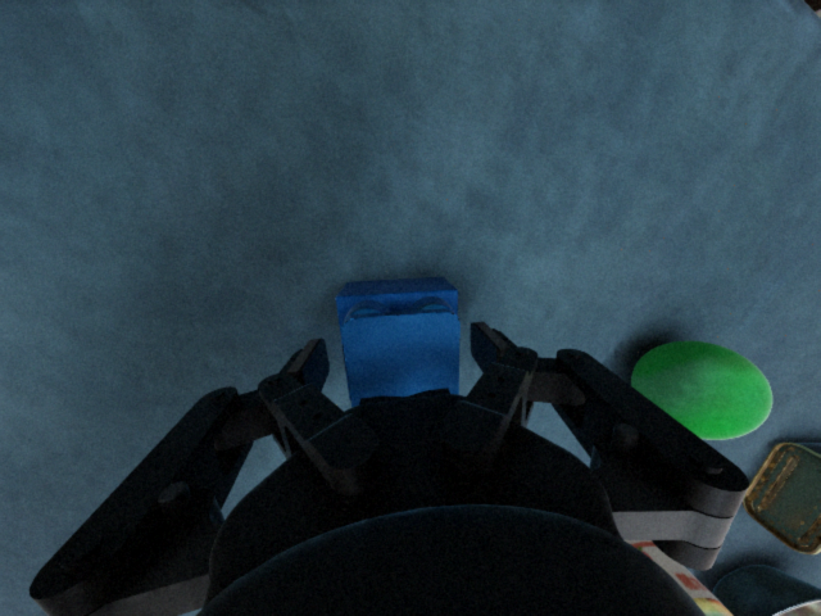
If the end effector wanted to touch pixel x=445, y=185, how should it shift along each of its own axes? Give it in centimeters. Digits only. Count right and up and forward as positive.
[3.0, 9.0, 2.1]
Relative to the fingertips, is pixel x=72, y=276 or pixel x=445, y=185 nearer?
pixel x=445, y=185
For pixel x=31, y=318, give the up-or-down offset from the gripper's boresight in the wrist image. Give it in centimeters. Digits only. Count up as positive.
1.3
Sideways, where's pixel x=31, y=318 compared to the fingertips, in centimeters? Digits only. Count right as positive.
-22.5
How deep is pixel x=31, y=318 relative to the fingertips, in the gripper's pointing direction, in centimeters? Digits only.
2.4
